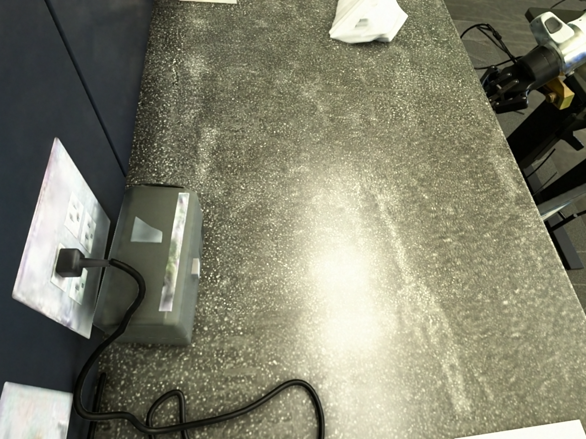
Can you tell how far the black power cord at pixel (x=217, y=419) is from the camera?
379 mm.
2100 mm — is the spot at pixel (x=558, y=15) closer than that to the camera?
Yes.
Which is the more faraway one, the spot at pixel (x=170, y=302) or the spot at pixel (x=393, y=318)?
The spot at pixel (x=393, y=318).
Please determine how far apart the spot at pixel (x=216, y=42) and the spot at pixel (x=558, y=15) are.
1087 mm.
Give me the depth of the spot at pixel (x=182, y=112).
582 mm.
